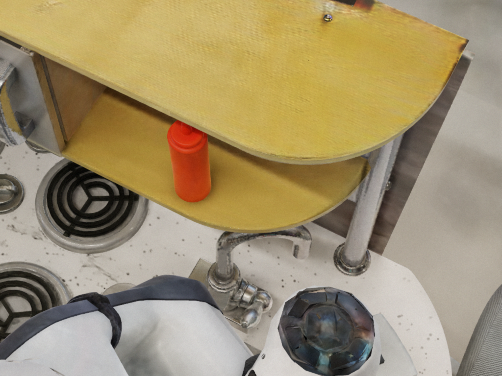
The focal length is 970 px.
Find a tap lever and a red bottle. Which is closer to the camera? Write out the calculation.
Tap lever: at (251, 315), depth ≈ 102.0 cm
Red bottle: at (187, 161), depth ≈ 83.7 cm
Depths: 83.7 < 102.0
Closer: red bottle
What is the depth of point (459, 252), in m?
1.764
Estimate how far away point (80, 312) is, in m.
0.590
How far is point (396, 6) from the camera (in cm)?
201.5
